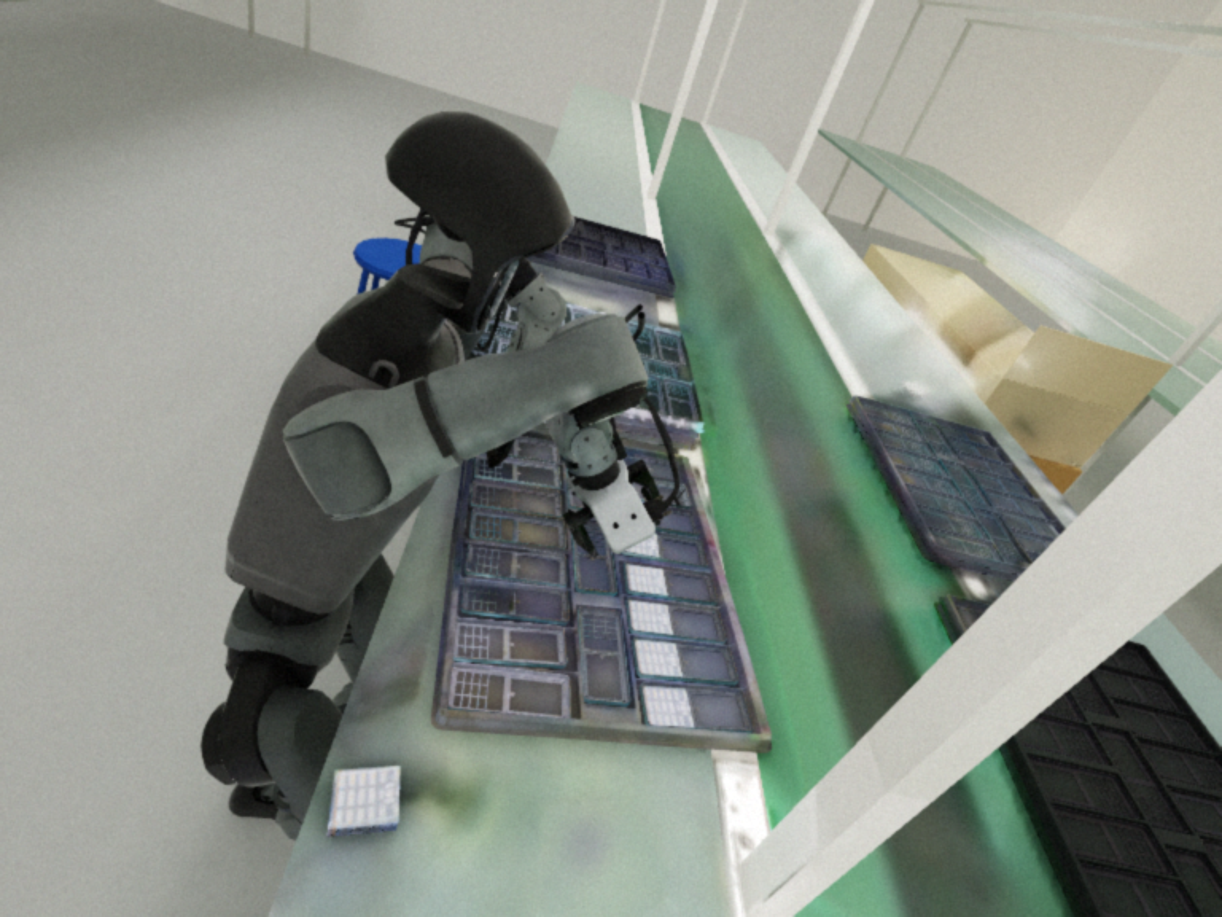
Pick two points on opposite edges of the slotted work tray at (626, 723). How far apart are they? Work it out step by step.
Physical span: about 37.9 cm
Edges: (445, 584), (733, 604)
Span in the image = sqrt((733 - 445)^2 + (604 - 584)^2) = 289 px
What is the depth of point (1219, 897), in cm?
74.7
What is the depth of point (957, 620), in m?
0.990
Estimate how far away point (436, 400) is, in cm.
43.6
